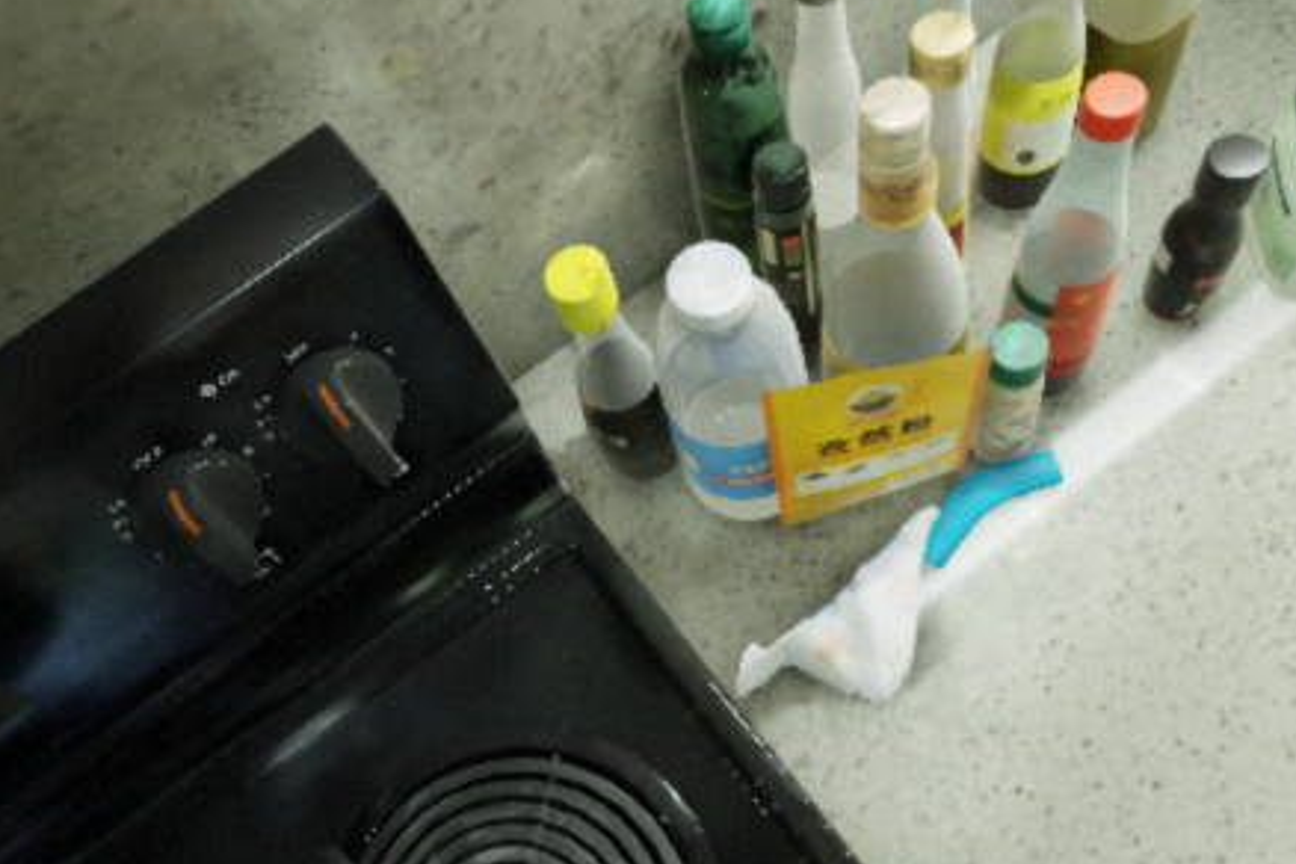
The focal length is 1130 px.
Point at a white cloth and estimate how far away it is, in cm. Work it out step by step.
Pixel: (868, 658)
Opposite edges: (834, 600), (900, 683)
Span in pixels = √((900 - 834)² + (683 - 600)²) = 106 px
True span ≈ 6.4 cm
Depth = focal length · true span / span in pixels = 1130 · 6.4 / 106 = 68.2 cm
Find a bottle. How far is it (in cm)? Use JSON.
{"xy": [1060, 306], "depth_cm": 61.5}
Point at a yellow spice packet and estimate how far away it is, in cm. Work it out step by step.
Pixel: (930, 400)
Opposite edges: (772, 459), (979, 412)
Span in pixels = √((979 - 772)² + (459 - 412)²) = 212 px
True span ≈ 11.5 cm
Depth = focal length · true span / span in pixels = 1130 · 11.5 / 212 = 61.3 cm
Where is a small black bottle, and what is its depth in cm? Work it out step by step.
Pixel: (1220, 176)
Opposite edges: (1174, 209), (1242, 247)
Span in pixels = √((1242 - 1174)² + (247 - 209)²) = 78 px
True span ≈ 4.3 cm
Depth = focal length · true span / span in pixels = 1130 · 4.3 / 78 = 62.3 cm
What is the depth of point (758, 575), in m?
0.703
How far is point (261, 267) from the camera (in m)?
0.439
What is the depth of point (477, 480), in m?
0.603
